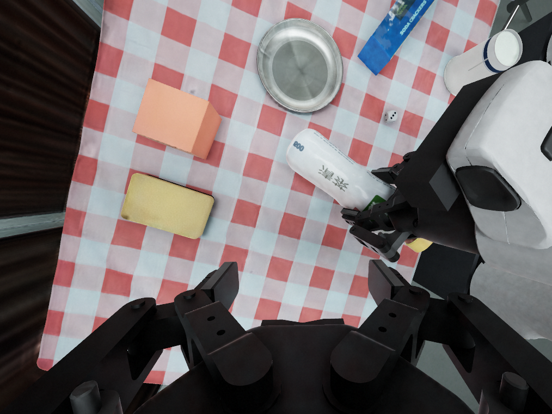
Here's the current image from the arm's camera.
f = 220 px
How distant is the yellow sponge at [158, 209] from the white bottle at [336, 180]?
0.257 meters
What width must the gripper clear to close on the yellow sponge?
0.073 meters
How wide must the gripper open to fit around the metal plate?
0.138 meters
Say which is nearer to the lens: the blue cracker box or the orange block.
the orange block
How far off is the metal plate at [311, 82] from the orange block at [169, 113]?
0.222 meters
